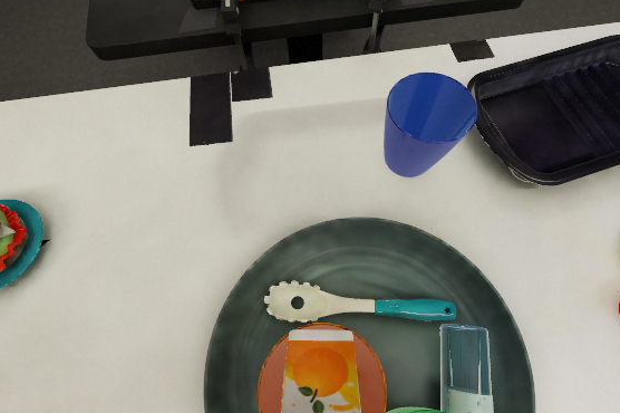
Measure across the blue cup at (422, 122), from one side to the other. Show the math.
True size ≈ 7.6 cm
Edges: (390, 90), (450, 150)
Size in the image = √((450 - 390)² + (150 - 90)²) = 85 px
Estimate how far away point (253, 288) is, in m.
0.27
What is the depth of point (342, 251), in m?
0.29
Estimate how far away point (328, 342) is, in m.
0.18
